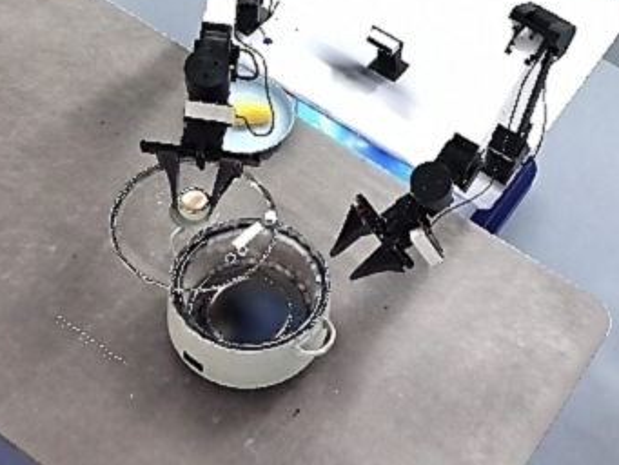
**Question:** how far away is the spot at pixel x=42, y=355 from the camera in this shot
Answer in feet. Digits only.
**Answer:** 4.9

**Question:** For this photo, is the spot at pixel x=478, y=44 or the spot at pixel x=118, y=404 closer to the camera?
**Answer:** spot at pixel x=118, y=404

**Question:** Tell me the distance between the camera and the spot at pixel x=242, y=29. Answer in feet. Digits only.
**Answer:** 6.3

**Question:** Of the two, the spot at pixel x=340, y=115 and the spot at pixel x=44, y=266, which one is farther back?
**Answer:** spot at pixel x=340, y=115

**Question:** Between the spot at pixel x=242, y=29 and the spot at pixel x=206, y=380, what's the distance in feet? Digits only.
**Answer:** 2.5

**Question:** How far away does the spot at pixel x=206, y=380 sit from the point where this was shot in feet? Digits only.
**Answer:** 4.9

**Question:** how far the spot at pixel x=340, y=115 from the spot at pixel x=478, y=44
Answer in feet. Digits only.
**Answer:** 1.2

